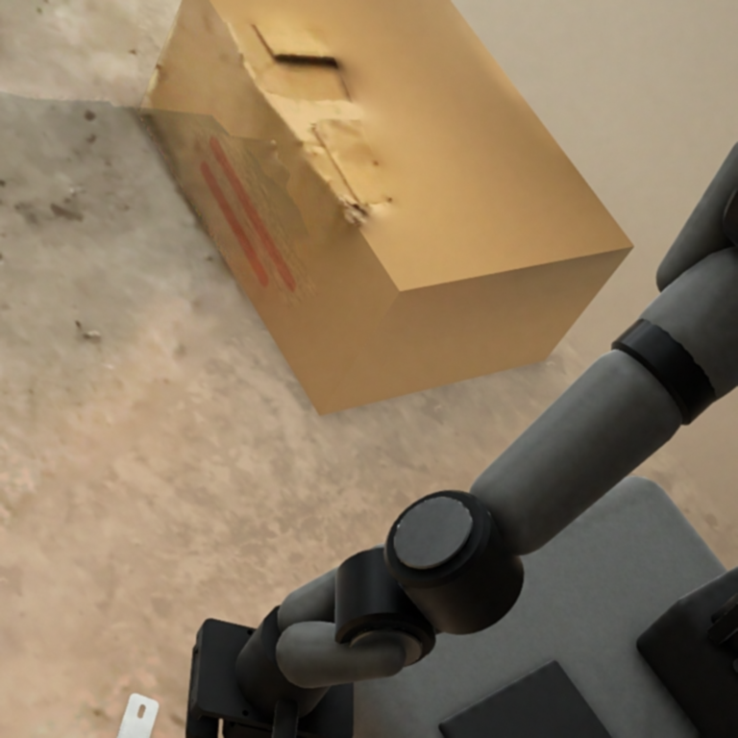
### Depth estimate for the carton near 381,258, please. Reply in plain English.
About 1.59 m.

### Depth estimate for the point at 537,249, please. Reply in plain English.
About 1.70 m.

### Depth estimate for the silver metal ruler near 129,729, please. Reply in plain English.
About 1.38 m.

### Depth estimate for the point at 628,613, please. Reply in plain English.
About 1.44 m.

### Depth estimate for the point at 533,235, please. Reply in plain English.
About 1.72 m.

### Depth estimate for the point at 702,234, please. Reply in plain English.
About 0.87 m.

### The silver metal ruler near 129,729 and the carton near 381,258: distance? Reply in plain English.
0.54 m

### What depth does the camera see the point at 293,344 at? Reply in plain English.
Close to 1.73 m.

